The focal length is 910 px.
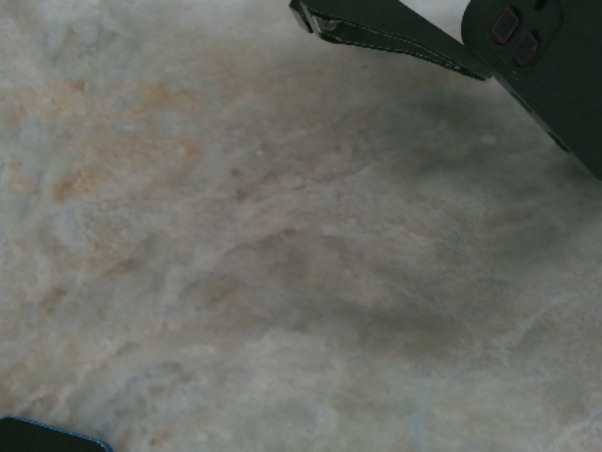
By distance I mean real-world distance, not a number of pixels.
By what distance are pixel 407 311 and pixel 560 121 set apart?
0.13 m

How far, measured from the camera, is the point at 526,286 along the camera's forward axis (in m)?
0.45

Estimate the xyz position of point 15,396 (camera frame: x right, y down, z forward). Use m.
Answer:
(-0.155, 0.092, 0.493)

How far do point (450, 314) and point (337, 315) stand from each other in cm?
5.8

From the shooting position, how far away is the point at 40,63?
53.6 cm

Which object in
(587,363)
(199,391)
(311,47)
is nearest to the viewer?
(587,363)

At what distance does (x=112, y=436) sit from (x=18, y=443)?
0.05 metres

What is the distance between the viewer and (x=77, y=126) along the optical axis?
522mm

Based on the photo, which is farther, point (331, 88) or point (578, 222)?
point (331, 88)

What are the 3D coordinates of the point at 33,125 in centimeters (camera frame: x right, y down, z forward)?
(-15.5, -5.8, 52.8)

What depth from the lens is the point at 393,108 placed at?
48.7 centimetres

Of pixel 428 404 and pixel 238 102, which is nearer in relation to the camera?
pixel 428 404

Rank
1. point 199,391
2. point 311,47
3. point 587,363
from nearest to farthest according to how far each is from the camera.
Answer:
point 587,363 → point 199,391 → point 311,47

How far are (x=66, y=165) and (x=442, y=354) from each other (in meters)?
0.24

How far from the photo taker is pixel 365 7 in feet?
1.09

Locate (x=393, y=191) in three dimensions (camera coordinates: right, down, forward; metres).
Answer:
(0.049, -0.018, 0.477)

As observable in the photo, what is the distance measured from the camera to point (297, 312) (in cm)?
47.3

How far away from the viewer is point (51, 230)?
1.676ft

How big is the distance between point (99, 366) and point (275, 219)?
123 millimetres

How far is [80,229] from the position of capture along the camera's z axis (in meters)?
0.51

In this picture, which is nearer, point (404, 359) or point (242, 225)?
point (404, 359)

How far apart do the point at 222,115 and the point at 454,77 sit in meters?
0.13

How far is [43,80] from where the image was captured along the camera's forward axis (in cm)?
53.3
